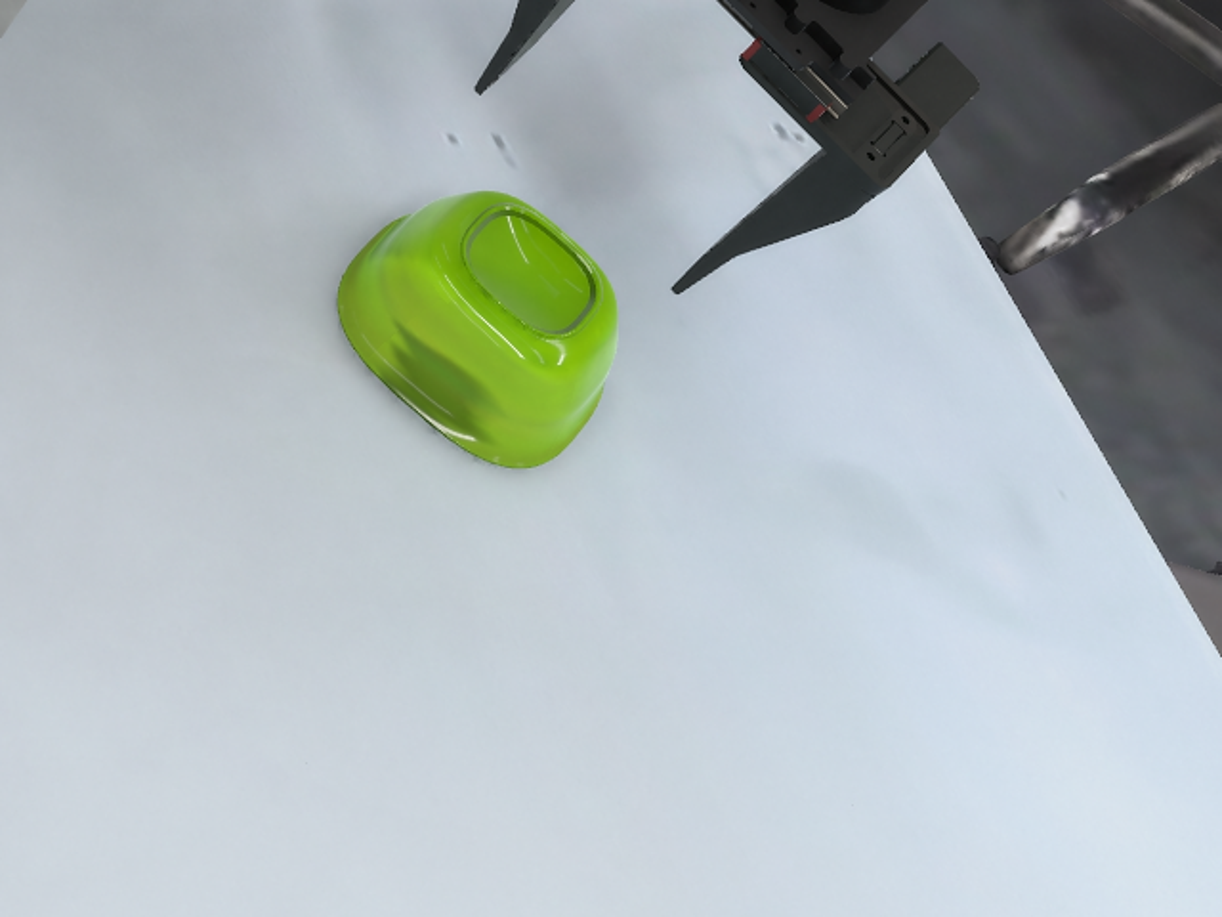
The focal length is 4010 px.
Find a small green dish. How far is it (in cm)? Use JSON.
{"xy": [449, 298], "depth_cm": 131.5}
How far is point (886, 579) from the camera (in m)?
1.412
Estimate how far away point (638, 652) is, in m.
1.320
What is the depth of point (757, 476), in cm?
140.5
